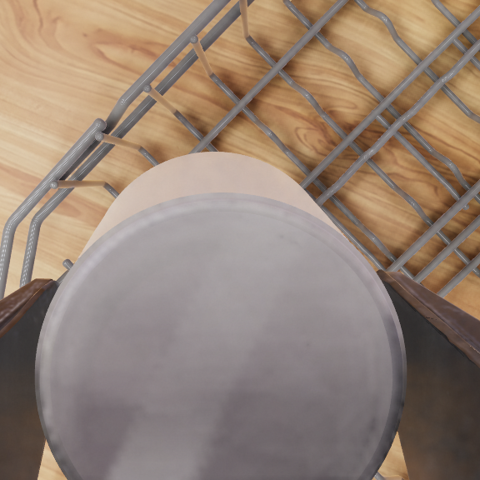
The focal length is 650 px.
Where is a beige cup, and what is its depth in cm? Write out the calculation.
Position in the image: (283, 330)
Endpoints: (46, 315), (397, 315)
Apparent size = 397 - 46 = 351 px
Real size ~ 5.6 cm
Depth = focal length * real size / apparent size = 650 * 5.6 / 351 = 10.4 cm
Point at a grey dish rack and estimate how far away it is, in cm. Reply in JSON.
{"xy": [58, 177], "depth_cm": 28.7}
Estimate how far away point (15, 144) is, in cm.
38.4
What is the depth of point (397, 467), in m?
0.389
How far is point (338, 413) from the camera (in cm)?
10.6
